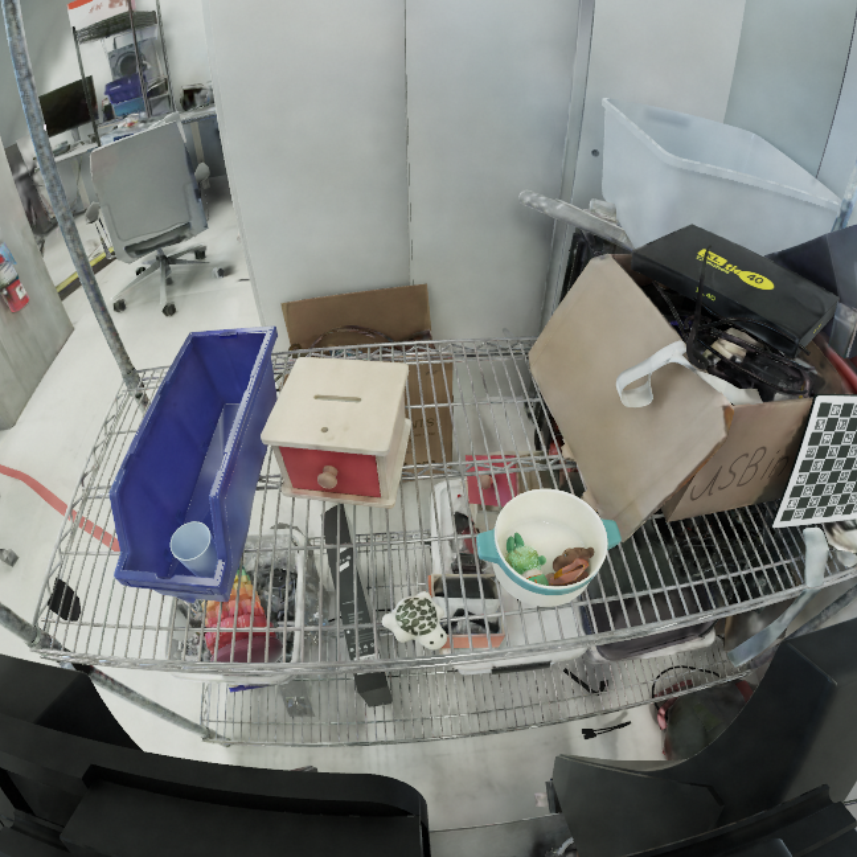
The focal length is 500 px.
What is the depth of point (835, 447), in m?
0.483
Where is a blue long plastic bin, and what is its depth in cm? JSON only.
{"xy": [203, 445], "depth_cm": 65.1}
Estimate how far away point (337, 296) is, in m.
1.405
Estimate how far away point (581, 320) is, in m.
0.682
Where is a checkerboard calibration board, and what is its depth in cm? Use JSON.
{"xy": [833, 463], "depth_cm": 49.6}
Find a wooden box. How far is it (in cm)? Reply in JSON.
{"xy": [324, 431], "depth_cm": 55.5}
